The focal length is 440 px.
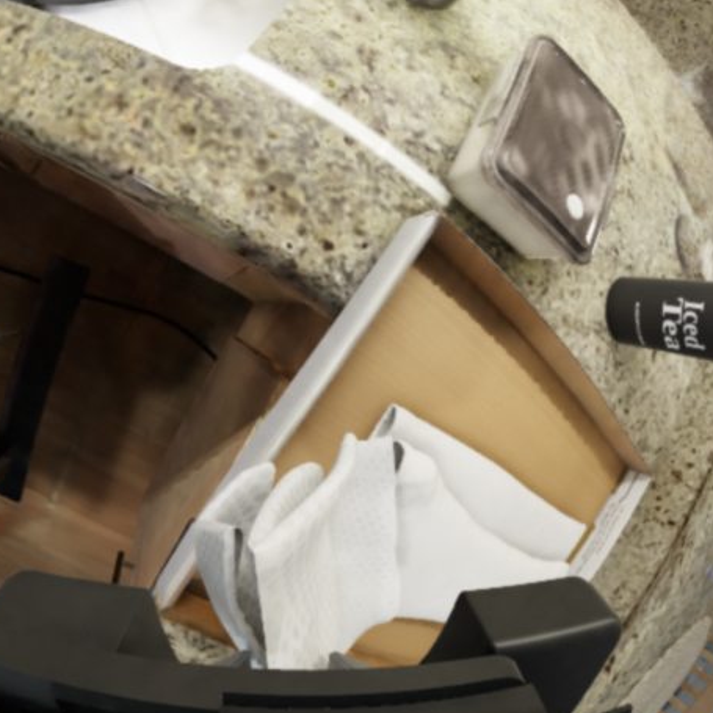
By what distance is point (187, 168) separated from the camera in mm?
247

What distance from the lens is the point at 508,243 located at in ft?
1.127

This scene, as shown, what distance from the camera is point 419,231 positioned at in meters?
0.275

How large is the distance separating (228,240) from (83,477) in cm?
104.5

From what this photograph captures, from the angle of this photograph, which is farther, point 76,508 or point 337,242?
point 76,508

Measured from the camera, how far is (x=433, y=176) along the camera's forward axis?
12.25 inches

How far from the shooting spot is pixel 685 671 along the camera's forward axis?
1.708 feet

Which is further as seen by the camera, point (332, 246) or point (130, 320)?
point (130, 320)

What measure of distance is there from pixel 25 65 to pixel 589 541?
2.255 ft

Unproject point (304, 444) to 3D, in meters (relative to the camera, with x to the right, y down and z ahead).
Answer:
(-0.035, 0.060, 0.295)

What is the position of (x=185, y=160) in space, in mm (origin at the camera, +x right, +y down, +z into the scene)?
(-104, -128, 246)

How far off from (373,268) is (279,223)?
0.070 meters

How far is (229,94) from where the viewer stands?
250 millimetres

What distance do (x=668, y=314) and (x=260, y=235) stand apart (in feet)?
1.148

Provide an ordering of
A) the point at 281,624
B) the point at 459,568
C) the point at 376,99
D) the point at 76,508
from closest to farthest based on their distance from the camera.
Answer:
the point at 281,624 → the point at 376,99 → the point at 459,568 → the point at 76,508

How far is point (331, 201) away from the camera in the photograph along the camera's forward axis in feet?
0.934

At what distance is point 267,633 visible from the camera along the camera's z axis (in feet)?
0.303
